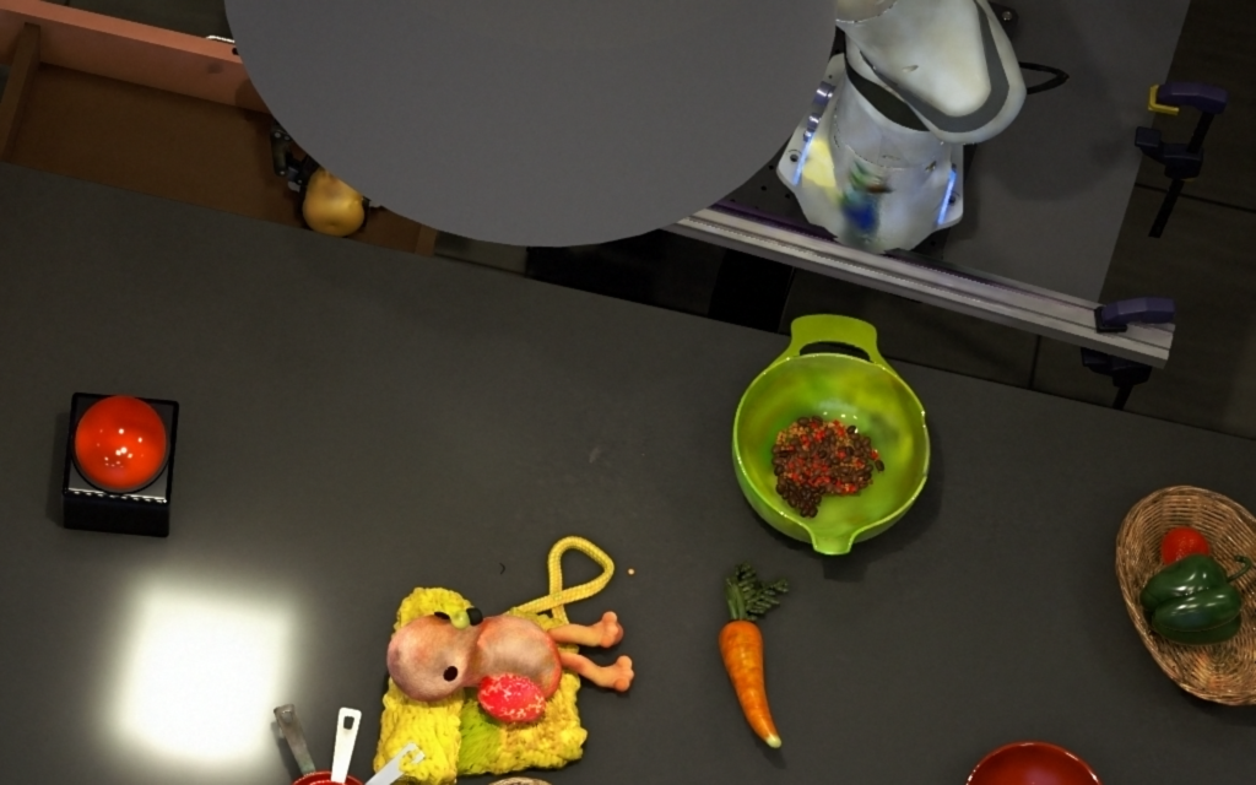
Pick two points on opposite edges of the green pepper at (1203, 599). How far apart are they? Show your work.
Physical size ≈ 9.4 cm
Opposite edges: (1139, 597), (1242, 601)
Size in pixels = sqrt((1242 - 1139)^2 + (601 - 597)^2) = 103 px
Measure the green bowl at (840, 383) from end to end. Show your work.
Physical size ≈ 18.5 cm
Opposite edges: (754, 380), (920, 491)
Size in pixels = sqrt((920 - 754)^2 + (491 - 380)^2) = 200 px
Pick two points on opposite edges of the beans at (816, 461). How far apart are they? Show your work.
Physical size ≈ 9.6 cm
Opposite edges: (777, 483), (863, 435)
Size in pixels = sqrt((863 - 777)^2 + (483 - 435)^2) = 98 px
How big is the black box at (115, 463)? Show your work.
Physical size ≈ 10.0 cm
Opposite edges: (65, 459), (175, 469)
Size in pixels = sqrt((175 - 65)^2 + (469 - 459)^2) = 110 px
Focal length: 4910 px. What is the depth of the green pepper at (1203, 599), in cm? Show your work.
Depth = focal length * physical size / size in pixels = 4910 * 9.4 / 103 = 448.1 cm
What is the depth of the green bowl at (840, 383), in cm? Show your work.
Depth = focal length * physical size / size in pixels = 4910 * 18.5 / 200 = 454.2 cm
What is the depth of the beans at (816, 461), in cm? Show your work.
Depth = focal length * physical size / size in pixels = 4910 * 9.6 / 98 = 481.0 cm
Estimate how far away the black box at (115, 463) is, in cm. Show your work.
Depth = focal length * physical size / size in pixels = 4910 * 10.0 / 110 = 446.4 cm
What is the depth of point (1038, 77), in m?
5.028
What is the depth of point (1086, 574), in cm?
460.4
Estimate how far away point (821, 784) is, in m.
4.477
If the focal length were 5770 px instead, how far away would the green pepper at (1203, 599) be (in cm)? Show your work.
Depth = focal length * physical size / size in pixels = 5770 * 9.4 / 103 = 526.6 cm
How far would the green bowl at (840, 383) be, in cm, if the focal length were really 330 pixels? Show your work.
Depth = focal length * physical size / size in pixels = 330 * 18.5 / 200 = 30.5 cm
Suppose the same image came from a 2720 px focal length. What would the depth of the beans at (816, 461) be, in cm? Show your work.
Depth = focal length * physical size / size in pixels = 2720 * 9.6 / 98 = 266.4 cm
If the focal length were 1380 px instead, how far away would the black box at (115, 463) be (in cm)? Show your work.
Depth = focal length * physical size / size in pixels = 1380 * 10.0 / 110 = 125.5 cm
